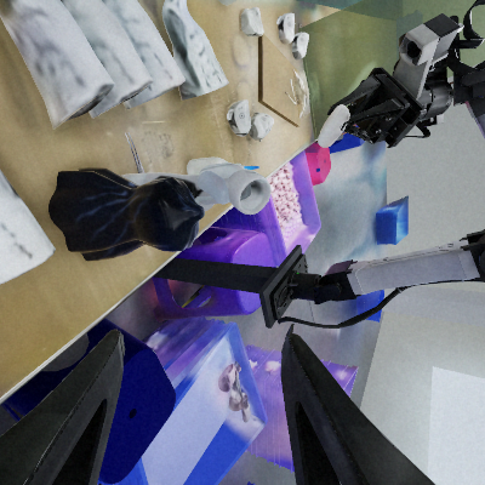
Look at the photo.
In the direction the gripper is pointing, how far off is the spot at pixel (32, 44), in cm?
21.9 cm.
Tell me whether the spot at pixel (226, 194) is left or right of the end effector.
Right.
From the tips of the fingers, how far forward along the approach axis is the spot at pixel (226, 194), in cm?
15.8 cm.
Measured only along the gripper's pointing direction, how far away from the fingertips is the spot at pixel (44, 79), in cm?
21.3 cm.
